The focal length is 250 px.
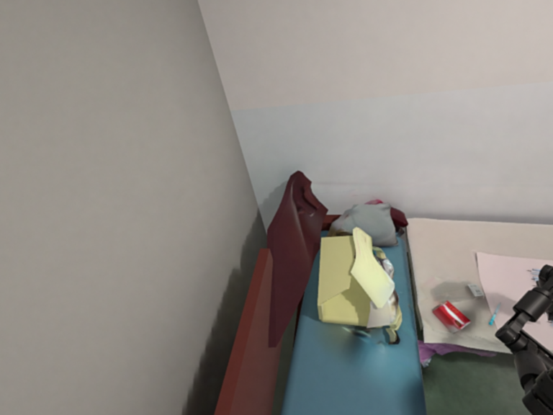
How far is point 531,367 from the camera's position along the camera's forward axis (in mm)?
747

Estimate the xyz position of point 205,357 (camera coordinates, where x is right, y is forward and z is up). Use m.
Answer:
(-0.375, 1.311, -0.791)

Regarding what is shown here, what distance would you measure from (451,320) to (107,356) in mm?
1480

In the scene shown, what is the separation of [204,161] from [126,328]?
2.685 feet

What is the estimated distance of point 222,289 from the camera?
4.966ft

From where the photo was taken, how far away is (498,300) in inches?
52.55

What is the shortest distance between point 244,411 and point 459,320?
3.616 ft

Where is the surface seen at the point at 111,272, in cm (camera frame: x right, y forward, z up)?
(-51.5, 77.6, -20.4)

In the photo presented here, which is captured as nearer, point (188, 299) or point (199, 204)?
point (188, 299)

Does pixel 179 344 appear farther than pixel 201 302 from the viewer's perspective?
No

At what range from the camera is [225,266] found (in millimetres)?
1545

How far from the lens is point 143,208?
0.905 m

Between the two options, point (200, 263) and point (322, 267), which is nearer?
point (200, 263)

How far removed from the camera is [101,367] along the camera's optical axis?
29.13 inches

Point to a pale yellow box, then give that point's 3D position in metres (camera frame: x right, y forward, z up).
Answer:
(342, 296), at (0.385, 1.448, -0.520)

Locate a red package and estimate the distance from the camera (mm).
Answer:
[451,321], 1240 mm

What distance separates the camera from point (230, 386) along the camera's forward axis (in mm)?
838

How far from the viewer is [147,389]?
916 mm

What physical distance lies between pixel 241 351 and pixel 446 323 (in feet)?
3.500
